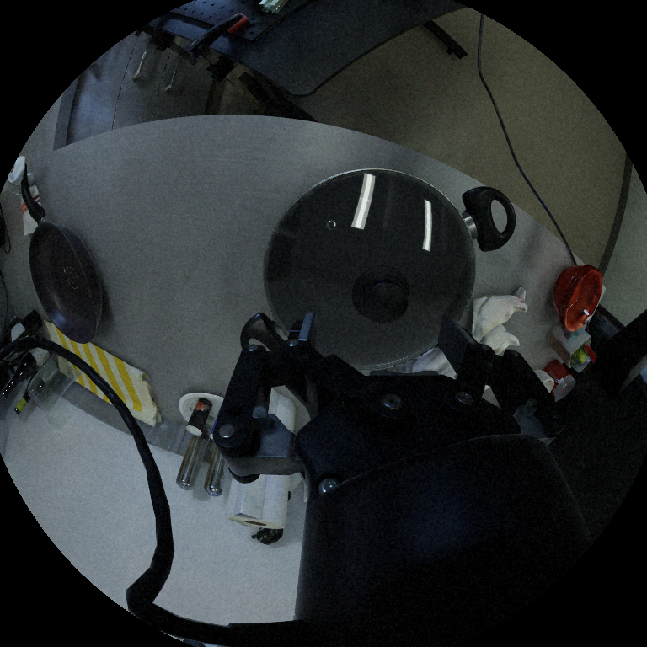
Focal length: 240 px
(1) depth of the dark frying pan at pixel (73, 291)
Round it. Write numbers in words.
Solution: fourteen inches
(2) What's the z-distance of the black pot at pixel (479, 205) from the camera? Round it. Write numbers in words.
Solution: eight inches
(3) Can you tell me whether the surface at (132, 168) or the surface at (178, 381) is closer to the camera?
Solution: the surface at (132, 168)
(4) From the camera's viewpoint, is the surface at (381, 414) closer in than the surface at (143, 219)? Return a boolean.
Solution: true
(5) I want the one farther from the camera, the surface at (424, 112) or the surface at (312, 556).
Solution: the surface at (424, 112)
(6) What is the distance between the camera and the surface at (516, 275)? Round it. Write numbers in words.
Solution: fourteen inches
